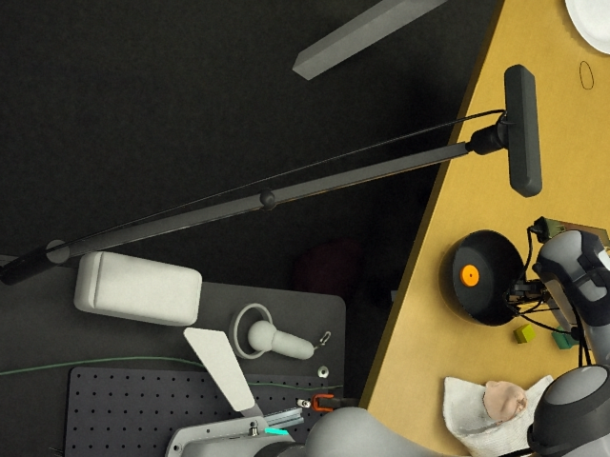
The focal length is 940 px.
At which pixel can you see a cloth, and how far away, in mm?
[514, 397], 1668 mm

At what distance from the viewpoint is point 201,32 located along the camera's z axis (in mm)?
2662

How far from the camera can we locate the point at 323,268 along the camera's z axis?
8.349 ft

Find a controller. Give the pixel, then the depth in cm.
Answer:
[261, 341], 153.4 cm

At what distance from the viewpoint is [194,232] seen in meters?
2.552

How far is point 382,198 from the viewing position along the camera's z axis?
9.491 ft

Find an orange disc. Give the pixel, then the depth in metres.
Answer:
(466, 277), 1.686 metres

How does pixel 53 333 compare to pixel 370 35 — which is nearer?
pixel 53 333

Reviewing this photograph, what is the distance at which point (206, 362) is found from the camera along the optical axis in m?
1.441

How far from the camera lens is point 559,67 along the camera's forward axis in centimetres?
191.8

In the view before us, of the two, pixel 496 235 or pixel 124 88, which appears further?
pixel 124 88

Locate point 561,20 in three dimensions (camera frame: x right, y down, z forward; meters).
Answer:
(0.531, -0.431, 1.945)

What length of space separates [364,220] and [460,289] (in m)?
1.170

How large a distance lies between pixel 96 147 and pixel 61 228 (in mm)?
239

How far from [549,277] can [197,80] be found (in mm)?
1548

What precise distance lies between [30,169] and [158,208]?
13.66 inches

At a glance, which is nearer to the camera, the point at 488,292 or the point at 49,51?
the point at 488,292

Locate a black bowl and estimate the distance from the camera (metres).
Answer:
[466, 306], 1.688 metres

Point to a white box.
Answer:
(123, 274)

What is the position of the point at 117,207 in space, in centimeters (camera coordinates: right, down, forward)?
(-48.8, -5.6, 245.2)

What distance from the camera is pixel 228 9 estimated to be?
2.719 meters

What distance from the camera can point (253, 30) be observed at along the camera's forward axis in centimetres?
275.0
